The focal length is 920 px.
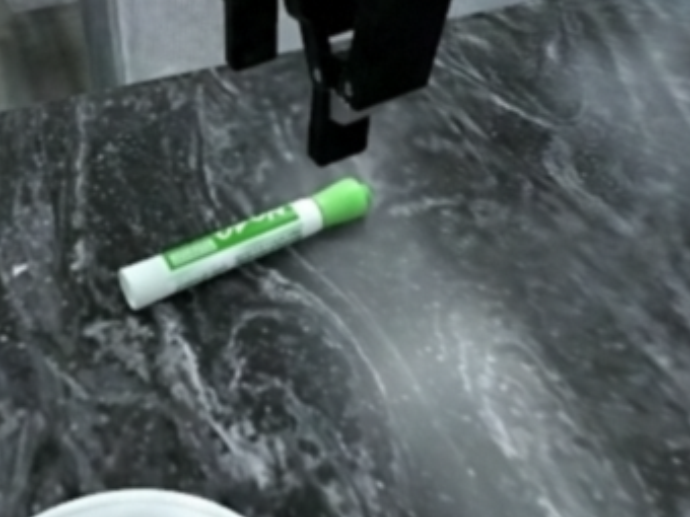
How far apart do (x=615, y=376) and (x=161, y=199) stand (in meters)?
0.22

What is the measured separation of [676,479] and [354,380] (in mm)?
124

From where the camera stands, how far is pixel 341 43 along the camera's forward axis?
1.730ft

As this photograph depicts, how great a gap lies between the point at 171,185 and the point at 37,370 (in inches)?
4.54

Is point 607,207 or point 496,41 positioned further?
point 496,41

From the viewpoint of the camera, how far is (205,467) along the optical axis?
343mm

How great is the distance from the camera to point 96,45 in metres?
1.23

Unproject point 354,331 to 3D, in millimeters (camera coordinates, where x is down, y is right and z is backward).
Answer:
(30, 4, -389)

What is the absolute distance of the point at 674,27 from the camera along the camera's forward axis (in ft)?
1.84

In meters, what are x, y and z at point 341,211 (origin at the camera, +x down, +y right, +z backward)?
(-0.021, -0.002, -0.418)

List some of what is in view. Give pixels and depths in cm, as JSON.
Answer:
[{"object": "green pen", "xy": [205, 258], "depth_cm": 38.9}]

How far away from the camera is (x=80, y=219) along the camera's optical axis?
42.0 cm

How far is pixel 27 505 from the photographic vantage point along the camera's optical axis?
12.92 inches

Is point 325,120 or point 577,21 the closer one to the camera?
point 325,120

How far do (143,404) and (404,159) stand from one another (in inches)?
7.28

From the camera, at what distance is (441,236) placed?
43.0cm

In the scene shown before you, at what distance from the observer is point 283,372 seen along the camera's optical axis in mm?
373

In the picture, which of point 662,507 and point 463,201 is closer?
point 662,507
